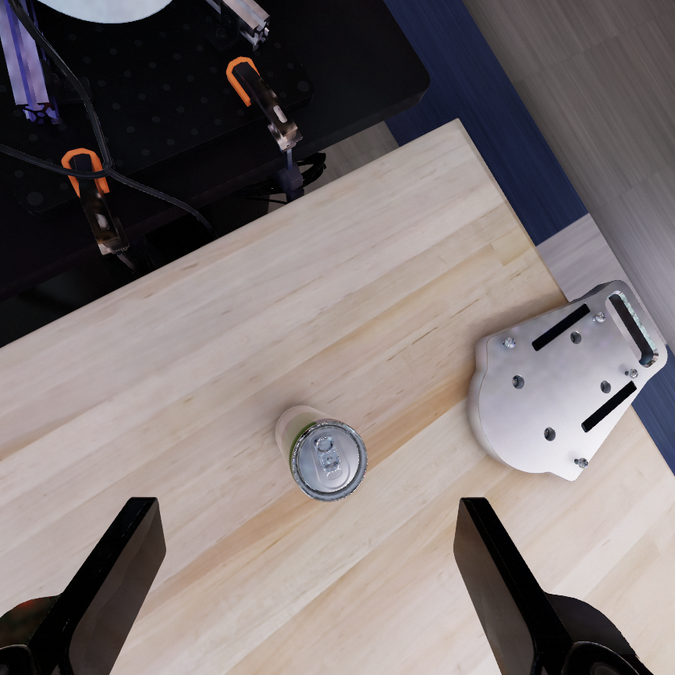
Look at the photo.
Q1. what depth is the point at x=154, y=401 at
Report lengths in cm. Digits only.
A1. 33

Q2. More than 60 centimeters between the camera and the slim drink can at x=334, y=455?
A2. no

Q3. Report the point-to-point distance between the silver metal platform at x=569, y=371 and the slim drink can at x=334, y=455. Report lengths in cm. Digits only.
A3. 34

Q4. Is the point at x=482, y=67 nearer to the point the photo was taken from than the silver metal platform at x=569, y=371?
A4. no

